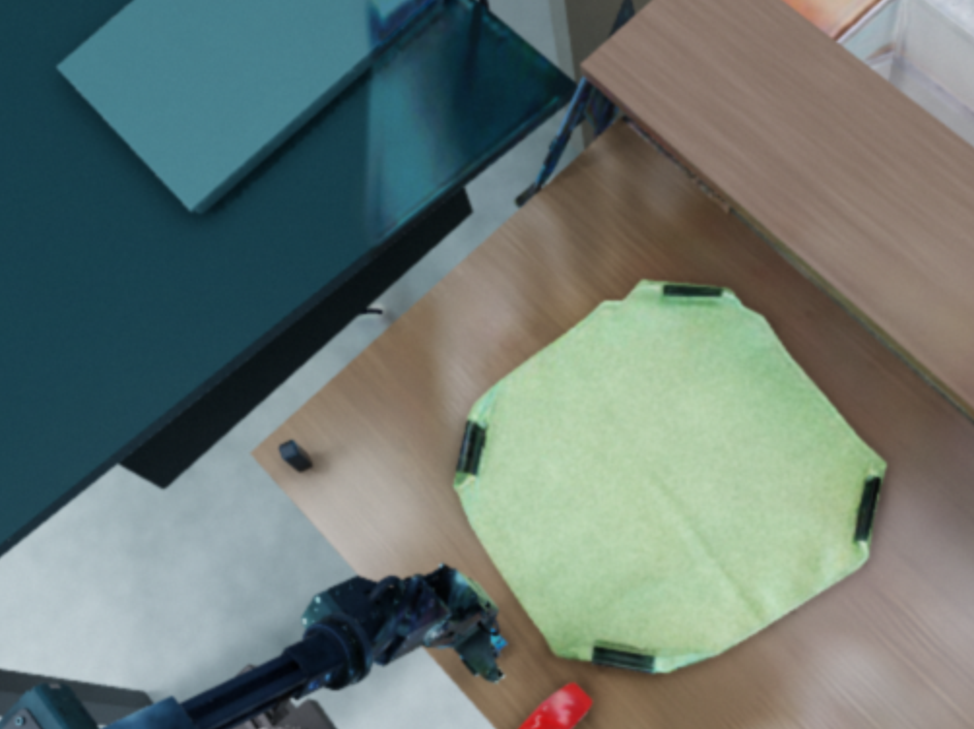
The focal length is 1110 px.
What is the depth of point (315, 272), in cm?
104.7
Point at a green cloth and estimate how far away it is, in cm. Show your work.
Location: (683, 538)
Endpoints: (506, 582), (812, 381)
Size in pixels = √((812 - 506)² + (582 - 381)²) = 366 px
Actual size ≈ 31.0 cm
Distance from the camera = focal length · actual size / size in pixels = 1110 · 31.0 / 366 = 94.0 cm
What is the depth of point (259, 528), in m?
1.79
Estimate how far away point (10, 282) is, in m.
1.11
